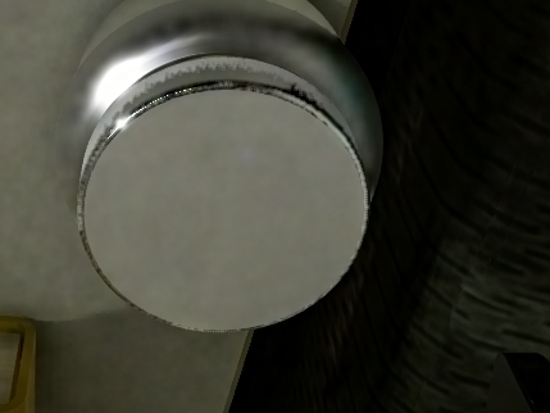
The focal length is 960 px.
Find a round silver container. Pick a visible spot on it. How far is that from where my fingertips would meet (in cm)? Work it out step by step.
Where the fingertips would meet: at (202, 338), depth ≈ 16.0 cm
Round silver container: at (226, 209), depth ≈ 20.6 cm
Forward = object depth - fingertip depth = 20.6 - 16.0 = 4.6 cm
Right of the fingertips ≈ 0.7 cm
Down from the fingertips ≈ -1.6 cm
Straight-line distance = √(forward² + right² + down²) = √(4.6² + 0.7² + (-1.6)²) = 4.9 cm
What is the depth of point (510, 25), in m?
0.33
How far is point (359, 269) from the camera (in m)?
0.45
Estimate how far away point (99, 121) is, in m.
0.22
